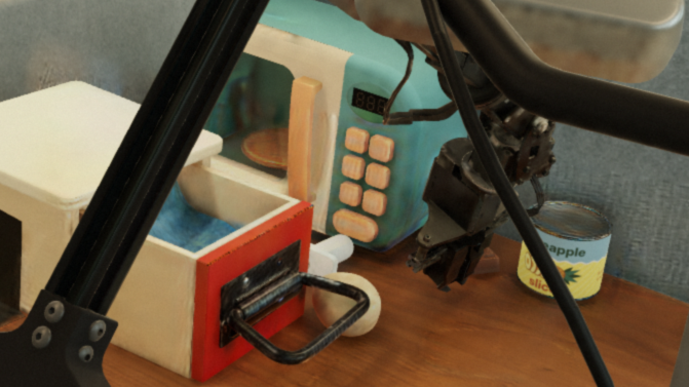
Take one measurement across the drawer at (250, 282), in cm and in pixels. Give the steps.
Real span ≈ 13.5 cm
Edge pixels: (206, 380), (289, 197)
Span in the image = √((289 − 206)² + (380 − 197)²) = 201 px
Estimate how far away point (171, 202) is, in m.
0.85
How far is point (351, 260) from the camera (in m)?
0.93
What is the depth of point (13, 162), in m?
0.78
